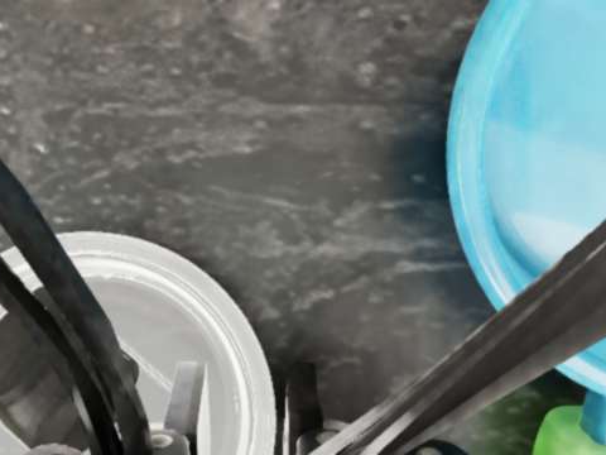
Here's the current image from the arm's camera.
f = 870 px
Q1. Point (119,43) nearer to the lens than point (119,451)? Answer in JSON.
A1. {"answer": false}

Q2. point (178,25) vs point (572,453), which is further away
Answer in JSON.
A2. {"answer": "point (178,25)"}

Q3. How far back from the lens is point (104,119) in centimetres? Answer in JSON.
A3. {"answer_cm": 22.5}

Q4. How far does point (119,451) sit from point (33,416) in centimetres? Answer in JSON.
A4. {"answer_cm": 5.7}

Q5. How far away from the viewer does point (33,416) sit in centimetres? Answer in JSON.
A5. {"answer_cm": 21.0}

